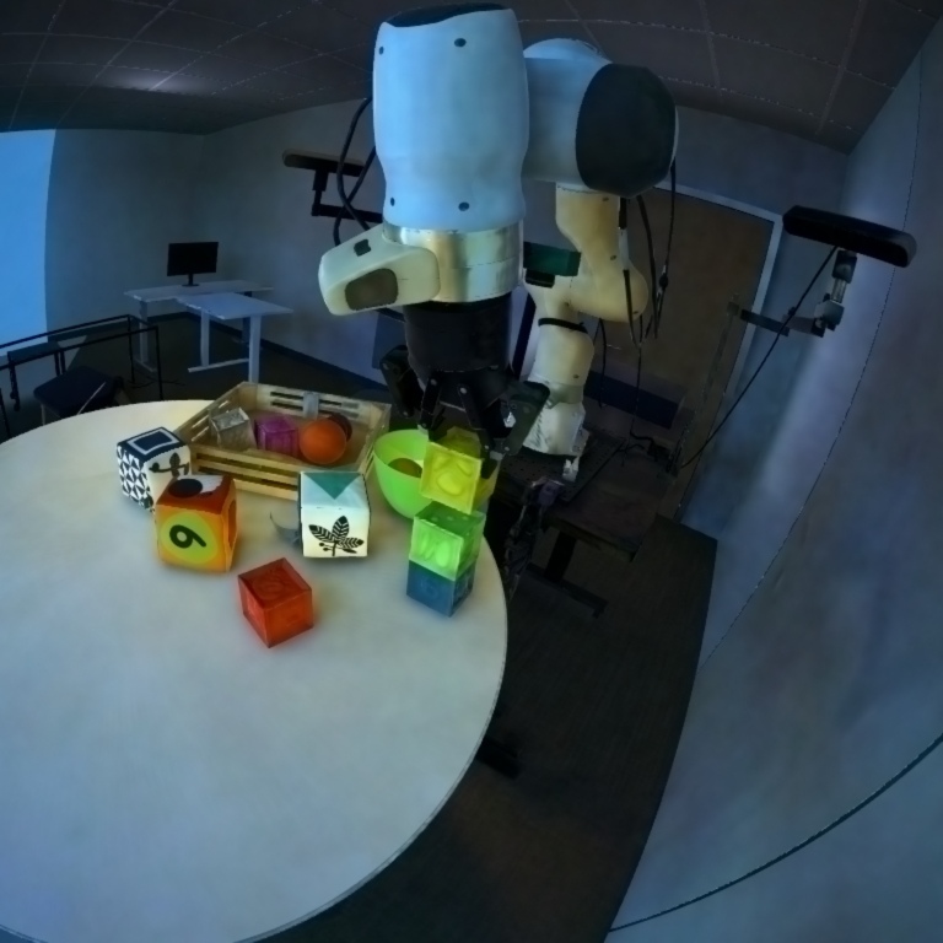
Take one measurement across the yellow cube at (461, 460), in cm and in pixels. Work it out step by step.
Physical size ≈ 7.4 cm
Edge pixels: (446, 505), (472, 432)
Apparent size = √((472 - 446)² + (505 - 432)²) = 77 px
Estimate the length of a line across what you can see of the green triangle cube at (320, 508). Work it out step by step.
Physical size ≈ 9.8 cm
Edge pixels: (320, 471), (320, 557)
Apparent size = 557 - 471 = 86 px
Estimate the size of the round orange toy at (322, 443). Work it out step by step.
Physical size ≈ 6.7 cm
Edge pixels: (322, 419), (322, 463)
Apparent size = 463 - 419 = 44 px
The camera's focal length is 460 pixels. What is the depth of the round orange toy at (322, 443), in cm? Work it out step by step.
Depth = focal length × physical size / apparent size = 460 × 6.7 / 44 = 70.0 cm
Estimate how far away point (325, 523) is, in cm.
47.5
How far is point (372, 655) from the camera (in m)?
0.406
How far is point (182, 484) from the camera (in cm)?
43.3
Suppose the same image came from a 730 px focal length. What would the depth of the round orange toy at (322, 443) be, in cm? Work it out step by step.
Depth = focal length × physical size / apparent size = 730 × 6.7 / 44 = 111.2 cm
